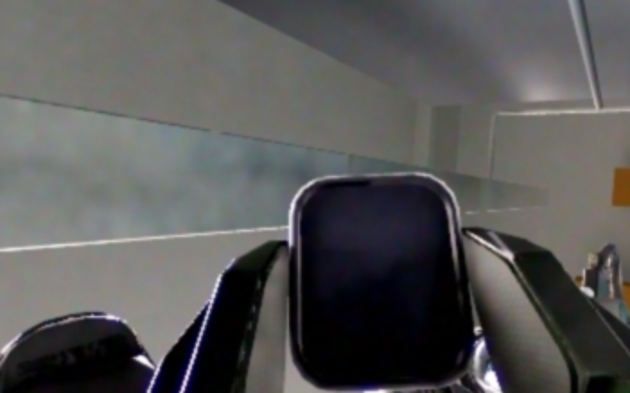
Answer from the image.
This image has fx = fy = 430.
Q: Check which of the spot at pixel (252, 345) and the watch case @ (390, 252) is farther from the camera.
A: the watch case @ (390, 252)
Q: Which of the spot at pixel (455, 244) and the spot at pixel (54, 137) is at the front, depth-wise?
A: the spot at pixel (455, 244)
Q: Depth to the spot at pixel (442, 293), please. Report lengths in centimetres.
A: 9.7 centimeters
Q: depth of the spot at pixel (311, 176) relative to the spot at pixel (243, 313), how much more
Report lengths in centimetres.
A: 89.9 centimeters
